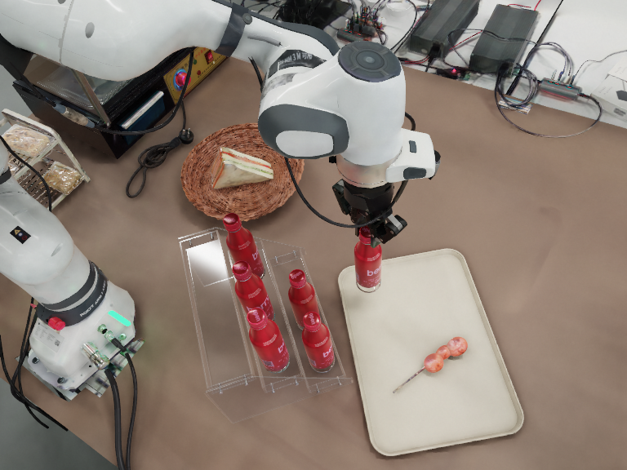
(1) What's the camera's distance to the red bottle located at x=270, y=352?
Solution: 81.1 centimetres.
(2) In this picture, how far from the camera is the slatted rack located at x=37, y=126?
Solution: 118.0 centimetres.
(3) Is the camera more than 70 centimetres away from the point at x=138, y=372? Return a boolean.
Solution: True
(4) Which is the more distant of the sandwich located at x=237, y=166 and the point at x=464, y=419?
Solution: The sandwich located at x=237, y=166.
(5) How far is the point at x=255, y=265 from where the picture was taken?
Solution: 95.6 centimetres.
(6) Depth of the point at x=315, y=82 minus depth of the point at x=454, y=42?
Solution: -91.4 centimetres.
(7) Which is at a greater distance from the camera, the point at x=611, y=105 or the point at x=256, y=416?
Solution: The point at x=611, y=105.
